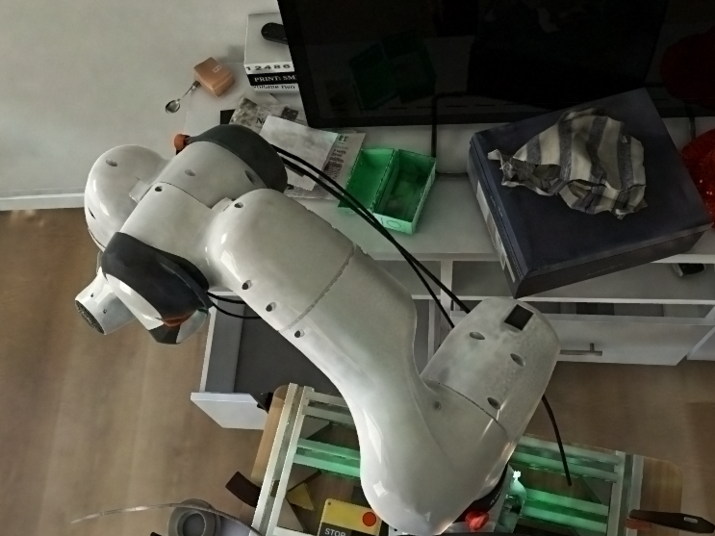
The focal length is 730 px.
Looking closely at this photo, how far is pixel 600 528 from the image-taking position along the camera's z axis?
992mm

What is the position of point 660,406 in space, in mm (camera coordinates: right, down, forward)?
(723, 332, 1786)

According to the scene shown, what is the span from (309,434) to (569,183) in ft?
1.83

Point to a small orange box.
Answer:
(217, 75)

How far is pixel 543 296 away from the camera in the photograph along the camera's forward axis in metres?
1.51

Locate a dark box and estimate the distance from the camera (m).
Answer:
[627, 258], 1.245 m

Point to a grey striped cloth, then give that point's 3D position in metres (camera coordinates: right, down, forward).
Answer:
[582,159], at (0.337, -0.163, 1.131)

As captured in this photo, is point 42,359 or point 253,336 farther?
point 42,359

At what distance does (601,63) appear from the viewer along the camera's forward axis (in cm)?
126.7

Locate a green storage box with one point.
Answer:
[384, 174]

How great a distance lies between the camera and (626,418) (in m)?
1.78

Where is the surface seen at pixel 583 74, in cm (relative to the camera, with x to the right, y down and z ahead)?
(38.5, -32.9, 129.1)

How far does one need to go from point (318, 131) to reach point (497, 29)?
40.9 cm

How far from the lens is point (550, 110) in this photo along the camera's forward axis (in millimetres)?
1377

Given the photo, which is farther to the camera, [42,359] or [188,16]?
[42,359]

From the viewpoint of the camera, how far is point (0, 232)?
2.19 m

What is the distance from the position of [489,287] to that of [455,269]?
0.258 ft

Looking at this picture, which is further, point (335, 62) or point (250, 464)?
point (250, 464)

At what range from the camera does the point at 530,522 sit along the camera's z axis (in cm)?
103.8

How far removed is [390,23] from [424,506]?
2.690ft

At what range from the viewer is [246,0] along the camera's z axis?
4.804ft
